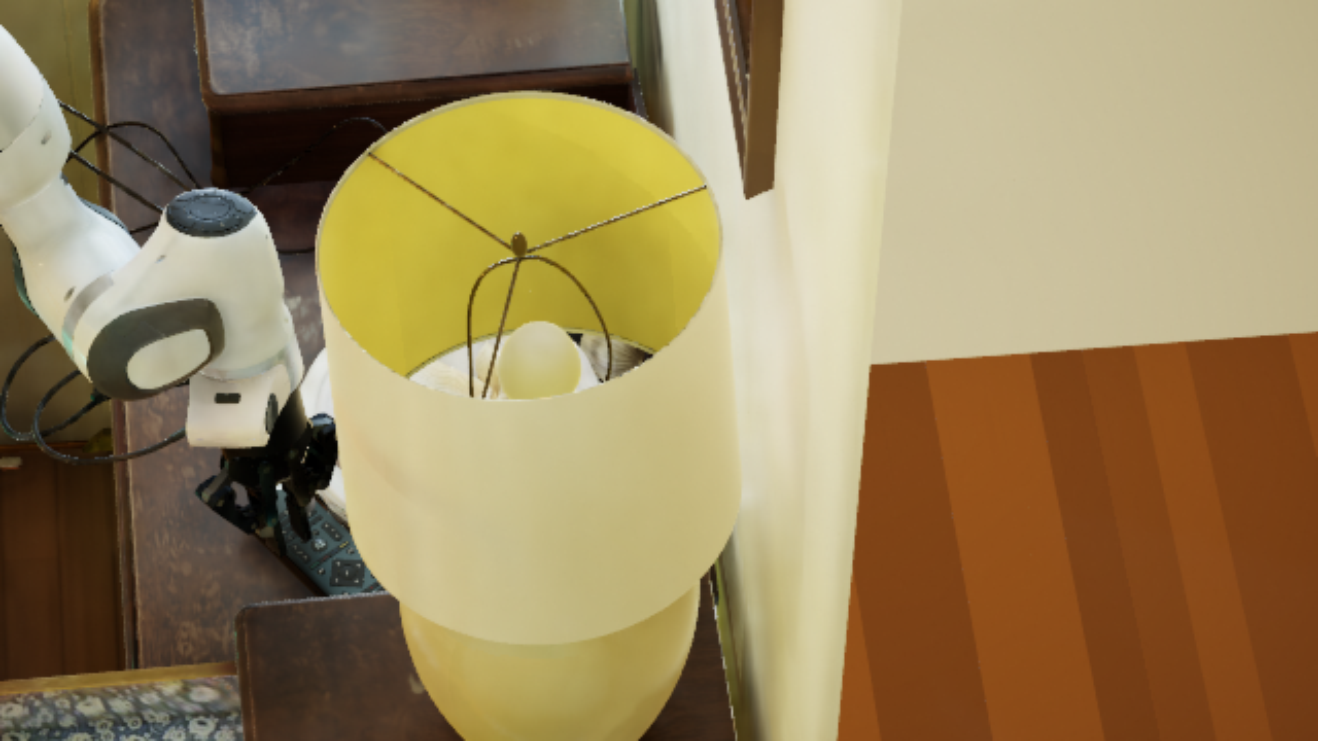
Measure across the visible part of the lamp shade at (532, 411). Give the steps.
Actual size ≈ 39.3 cm
Opposite edges: (506, 92), (551, 644)
Size in the image = √((551 − 506)² + (644 − 92)²) = 554 px
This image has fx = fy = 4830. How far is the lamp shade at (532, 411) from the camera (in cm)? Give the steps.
Depth = focal length × actual size ÷ size in the image = 4830 × 39.3 ÷ 554 = 342.6 cm
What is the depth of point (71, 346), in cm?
374.5
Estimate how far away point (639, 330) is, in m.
3.601
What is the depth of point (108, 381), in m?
3.728
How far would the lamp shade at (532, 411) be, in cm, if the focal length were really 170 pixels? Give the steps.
Depth = focal length × actual size ÷ size in the image = 170 × 39.3 ÷ 554 = 12.1 cm
